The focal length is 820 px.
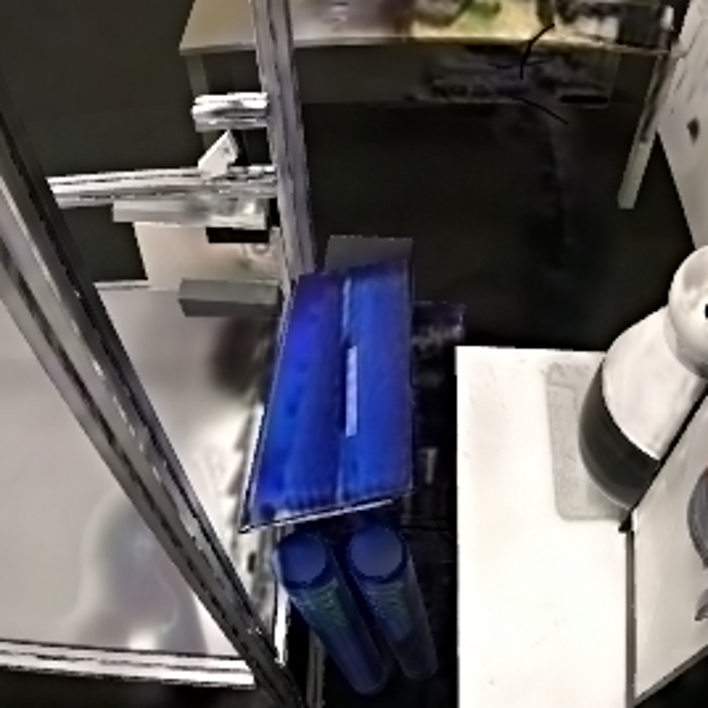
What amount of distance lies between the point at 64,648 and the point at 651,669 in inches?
35.63

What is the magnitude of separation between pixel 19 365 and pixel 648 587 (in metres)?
1.207

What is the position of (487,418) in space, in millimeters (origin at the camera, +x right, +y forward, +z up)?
(220, 1343, -105)

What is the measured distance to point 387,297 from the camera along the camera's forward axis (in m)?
1.317

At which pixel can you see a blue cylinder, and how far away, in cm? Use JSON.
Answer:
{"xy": [323, 593], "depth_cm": 115.0}

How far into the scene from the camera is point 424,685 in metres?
1.874

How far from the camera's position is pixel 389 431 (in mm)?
1173

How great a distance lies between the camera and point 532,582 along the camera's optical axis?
1174 mm

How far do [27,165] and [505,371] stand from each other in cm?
109.6

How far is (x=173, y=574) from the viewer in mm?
1265

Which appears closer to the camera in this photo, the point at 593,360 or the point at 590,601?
the point at 590,601

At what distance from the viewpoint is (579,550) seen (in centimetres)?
120.0

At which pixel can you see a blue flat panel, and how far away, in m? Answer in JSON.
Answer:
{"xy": [320, 476], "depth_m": 1.136}

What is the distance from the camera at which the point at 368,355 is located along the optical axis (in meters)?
1.253

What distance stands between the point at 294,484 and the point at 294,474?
0.65 inches

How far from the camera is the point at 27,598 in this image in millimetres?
1251

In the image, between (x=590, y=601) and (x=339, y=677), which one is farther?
(x=339, y=677)

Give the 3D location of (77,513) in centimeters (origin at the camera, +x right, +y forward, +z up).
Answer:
(-47.7, 133.7, -26.0)
